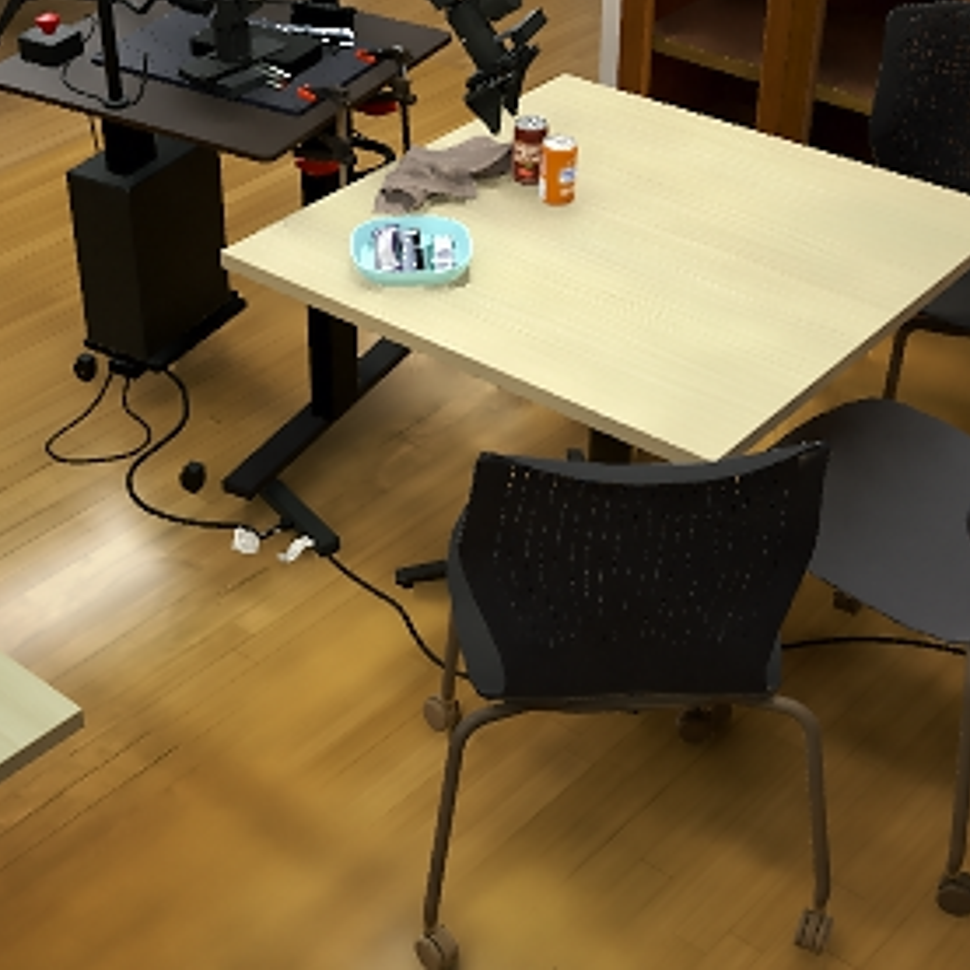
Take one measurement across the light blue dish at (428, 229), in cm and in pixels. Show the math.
Physical size ≈ 18.7 cm
Opposite edges: (351, 252), (471, 252)
Size in pixels = 471 - 351 = 120 px
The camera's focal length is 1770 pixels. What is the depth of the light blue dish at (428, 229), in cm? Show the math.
Depth = focal length * physical size / size in pixels = 1770 * 18.7 / 120 = 275.8 cm
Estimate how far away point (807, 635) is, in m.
3.050
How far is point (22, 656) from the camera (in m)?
3.075
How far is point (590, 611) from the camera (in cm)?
223.9
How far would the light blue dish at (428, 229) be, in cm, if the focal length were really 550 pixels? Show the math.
Depth = focal length * physical size / size in pixels = 550 * 18.7 / 120 = 85.7 cm
